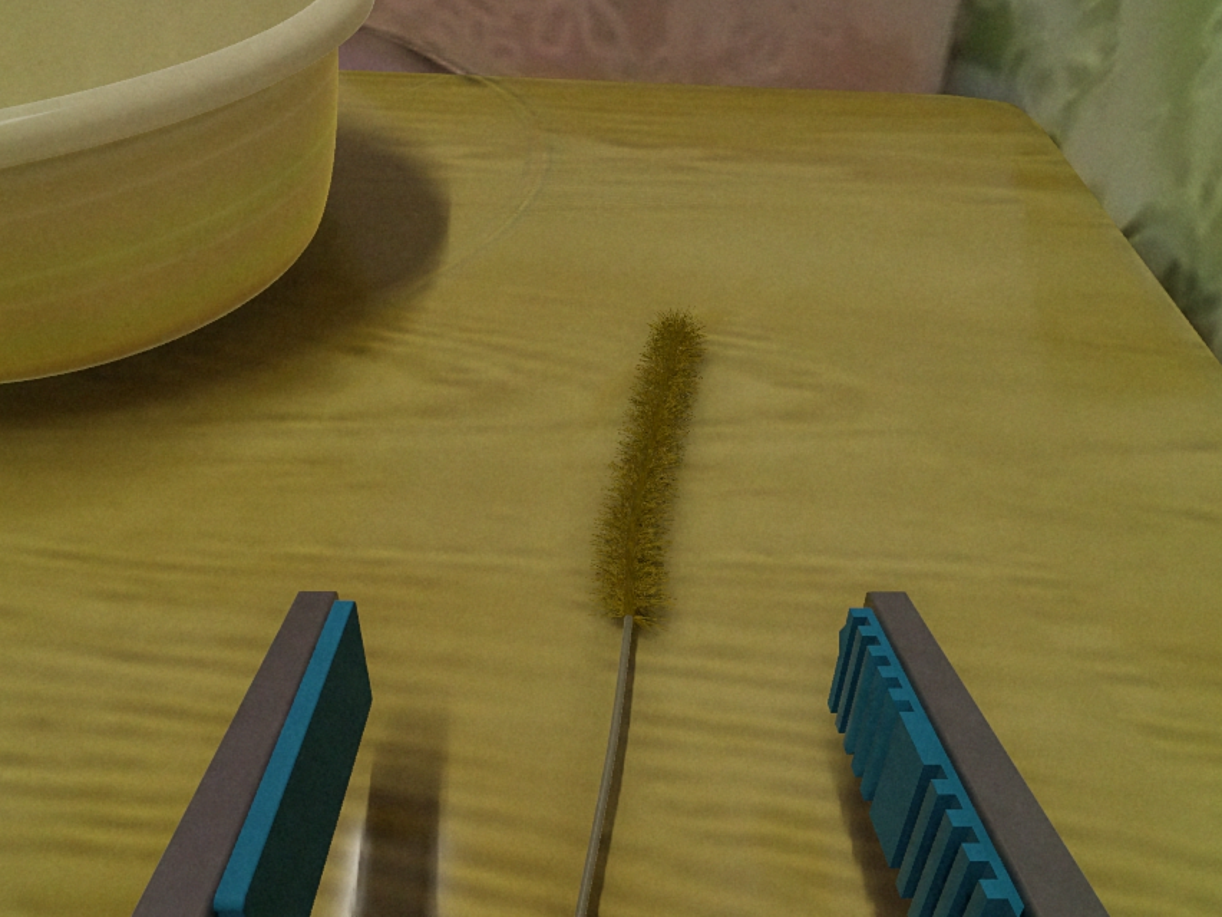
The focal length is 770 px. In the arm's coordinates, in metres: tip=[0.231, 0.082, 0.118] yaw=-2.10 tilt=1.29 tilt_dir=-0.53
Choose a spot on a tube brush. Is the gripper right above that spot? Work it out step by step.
Tube brush: at (627, 583)
Spot straight below the gripper: (595, 745)
Offset right in the image ≈ 0.007 m
Offset up in the image ≈ 0.030 m
Image right, in the arm's axes = (cos(yaw), sin(yaw)) = (cos(-2.10), sin(-2.10)) = (-0.505, -0.863)
Image up, in the arm's axes = (-sin(yaw), cos(yaw)) = (0.863, -0.505)
Move = offset right · image right + offset up · image up = 0.007 · (-0.505, -0.863) + 0.030 · (0.863, -0.505) = (0.022, -0.021) m
Target = tip + move = (0.231, 0.082) + (0.022, -0.021) = (0.253, 0.061) m
Distance to move = √(0.022² + (-0.021)²) = 0.030 m
Lined up (within 0.02 m)? 0.030 ≥ 0.02, so no
